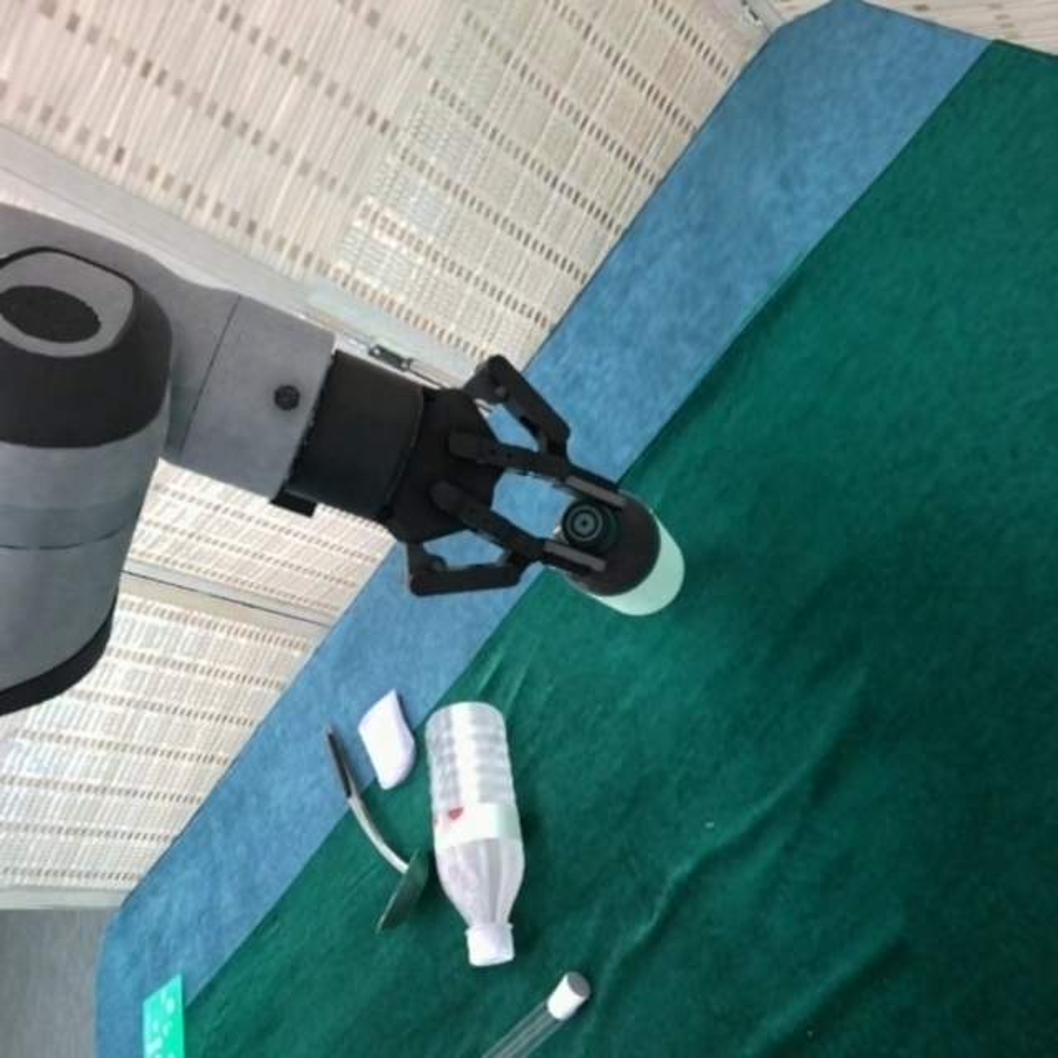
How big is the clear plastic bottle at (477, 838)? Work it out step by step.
Real span ≈ 16.9 cm
Edges: (460, 702), (488, 923)
Span in pixels = √((488 - 460)² + (923 - 702)²) = 223 px
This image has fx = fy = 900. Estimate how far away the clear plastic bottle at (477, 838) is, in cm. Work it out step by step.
Distance = focal length · real span / span in pixels = 900 · 16.9 / 223 = 68.2 cm
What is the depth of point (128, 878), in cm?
130.2
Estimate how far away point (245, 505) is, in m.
1.05
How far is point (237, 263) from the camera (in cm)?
77.5
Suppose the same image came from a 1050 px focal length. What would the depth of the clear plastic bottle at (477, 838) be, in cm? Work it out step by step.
Distance = focal length · real span / span in pixels = 1050 · 16.9 / 223 = 79.6 cm
